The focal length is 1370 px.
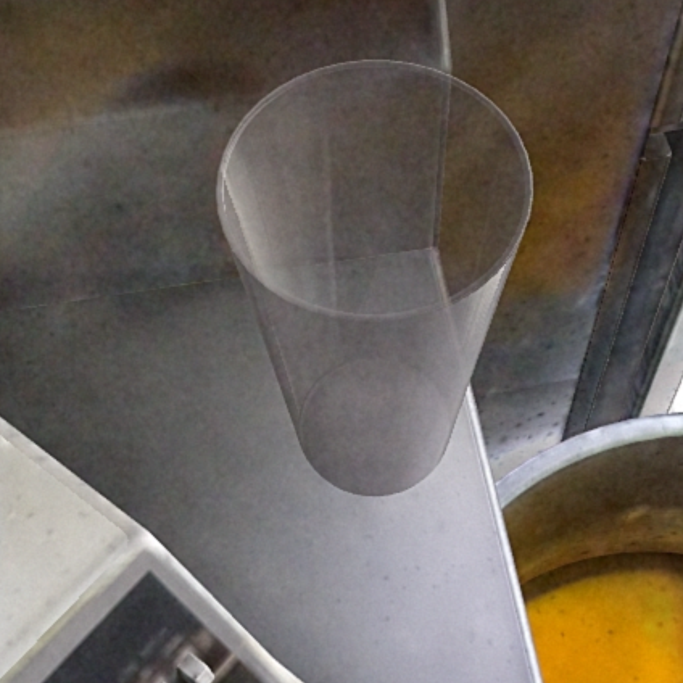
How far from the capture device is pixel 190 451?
53.8 cm

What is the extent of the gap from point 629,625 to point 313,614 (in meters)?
0.497

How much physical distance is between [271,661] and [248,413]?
0.131 metres

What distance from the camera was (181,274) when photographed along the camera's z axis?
0.567m

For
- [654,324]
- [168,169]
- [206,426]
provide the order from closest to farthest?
[168,169]
[206,426]
[654,324]

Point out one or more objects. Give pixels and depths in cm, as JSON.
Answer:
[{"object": "clear plastic cup", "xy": [414, 205], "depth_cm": 46.9}]

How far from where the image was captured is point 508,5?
1.725 ft

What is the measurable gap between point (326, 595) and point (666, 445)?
0.362 metres

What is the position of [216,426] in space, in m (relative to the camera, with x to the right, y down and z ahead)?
(-0.050, 0.034, 0.543)

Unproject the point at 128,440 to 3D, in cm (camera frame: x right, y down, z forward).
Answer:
(-8.5, 3.9, 54.1)

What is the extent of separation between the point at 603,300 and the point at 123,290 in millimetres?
291

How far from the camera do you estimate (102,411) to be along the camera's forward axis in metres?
0.547

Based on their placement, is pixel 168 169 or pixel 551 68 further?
pixel 551 68

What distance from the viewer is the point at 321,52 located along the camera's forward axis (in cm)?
47.3

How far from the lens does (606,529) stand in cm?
92.6

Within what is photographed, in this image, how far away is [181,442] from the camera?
1.773 ft

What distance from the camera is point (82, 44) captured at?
1.521 ft
